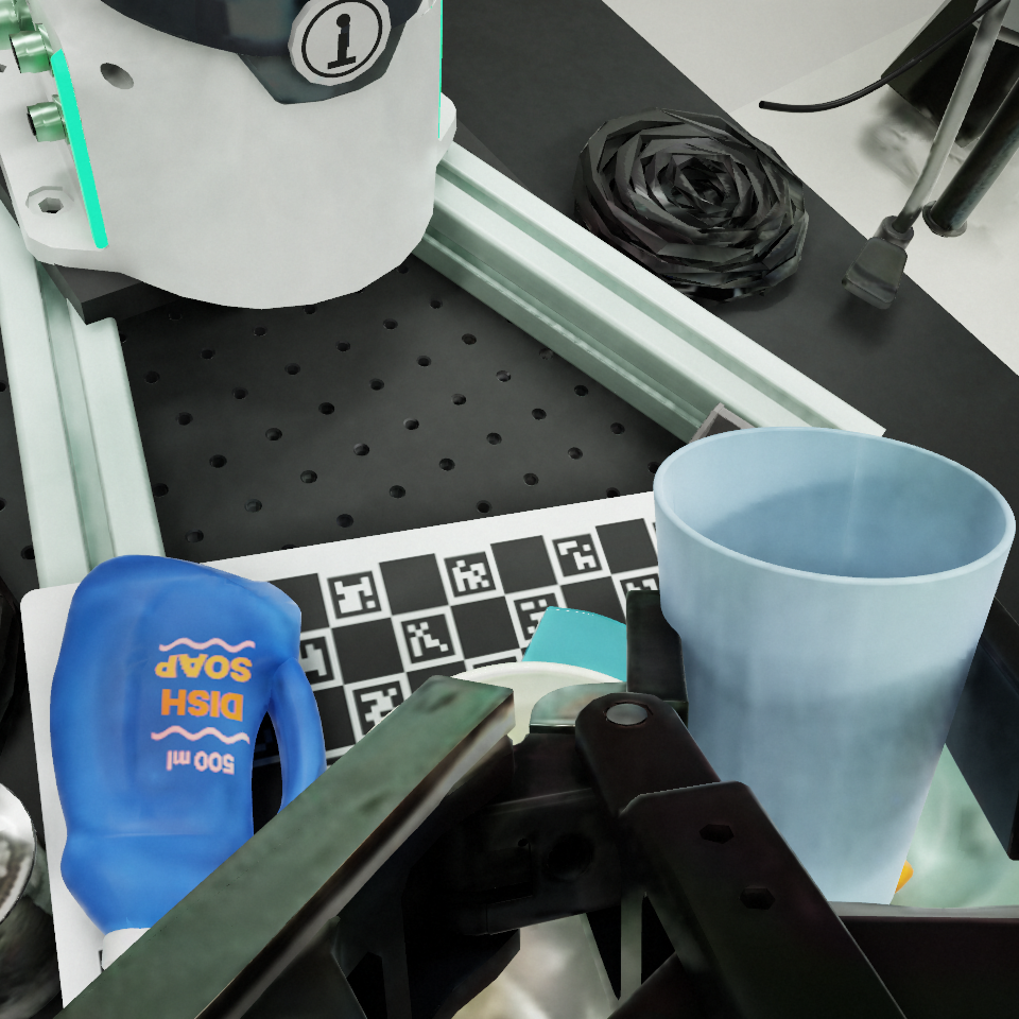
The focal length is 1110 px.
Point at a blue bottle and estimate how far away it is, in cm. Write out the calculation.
Location: (137, 624)
Endpoints: (51, 750), (322, 728)
Size in the image = √((322 - 51)² + (750 - 728)²) = 272 px
Physical size ≈ 7.1 cm
Distance from the camera = focal length × physical size / size in the image = 1110 × 7.1 / 272 = 29.0 cm
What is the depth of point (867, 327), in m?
0.588
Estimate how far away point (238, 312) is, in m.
0.487
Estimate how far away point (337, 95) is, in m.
0.368
